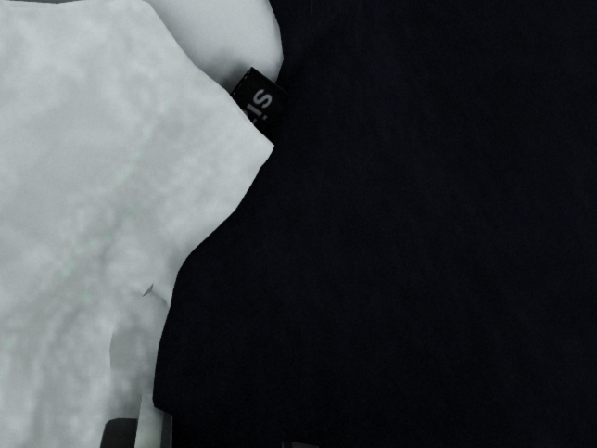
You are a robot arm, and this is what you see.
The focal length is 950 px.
Input: Robot, how far are your fingertips from the spot at pixel (50, 107)?
Output: approx. 0.075 meters
